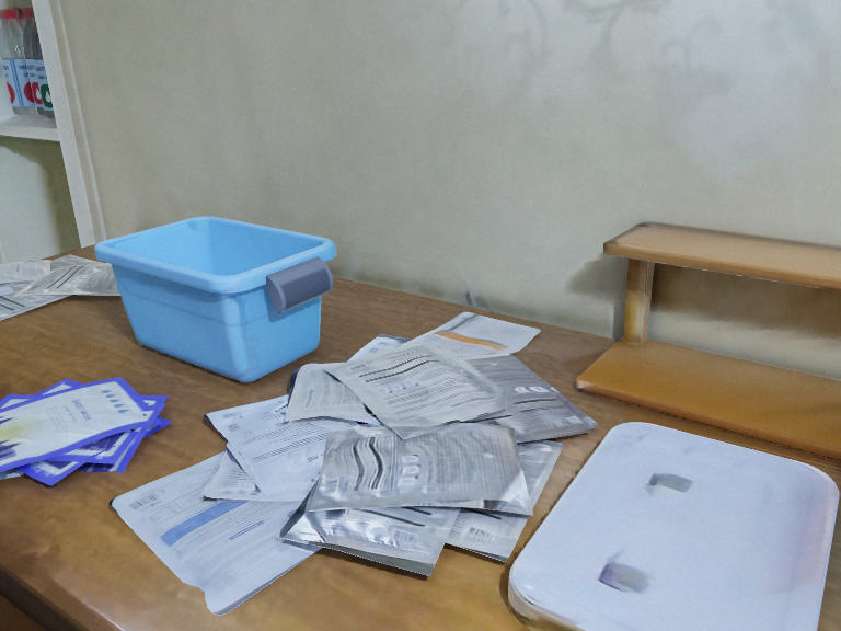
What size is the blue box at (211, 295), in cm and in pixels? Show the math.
Actual size ~ 23.7 cm
Edge pixels: (115, 277), (320, 316)
Size in pixels = sqrt((320 - 115)**2 + (316 - 277)**2) = 209 px
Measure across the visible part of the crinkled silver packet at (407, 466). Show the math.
Actual size ~ 16.6 cm
Edge pixels: (321, 465), (522, 469)
Size in pixels = sqrt((522 - 321)**2 + (469 - 465)**2) = 201 px
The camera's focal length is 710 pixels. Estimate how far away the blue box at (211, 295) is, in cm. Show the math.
Depth = focal length * actual size / size in pixels = 710 * 23.7 / 209 = 80.5 cm
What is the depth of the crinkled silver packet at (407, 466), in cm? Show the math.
Depth = focal length * actual size / size in pixels = 710 * 16.6 / 201 = 58.6 cm
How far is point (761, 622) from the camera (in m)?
0.424
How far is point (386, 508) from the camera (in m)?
0.536
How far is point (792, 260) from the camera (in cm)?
66.5
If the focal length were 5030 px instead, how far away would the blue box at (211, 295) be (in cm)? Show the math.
Depth = focal length * actual size / size in pixels = 5030 * 23.7 / 209 = 570.4 cm
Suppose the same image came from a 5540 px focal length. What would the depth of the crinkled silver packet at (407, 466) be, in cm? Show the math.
Depth = focal length * actual size / size in pixels = 5540 * 16.6 / 201 = 457.5 cm
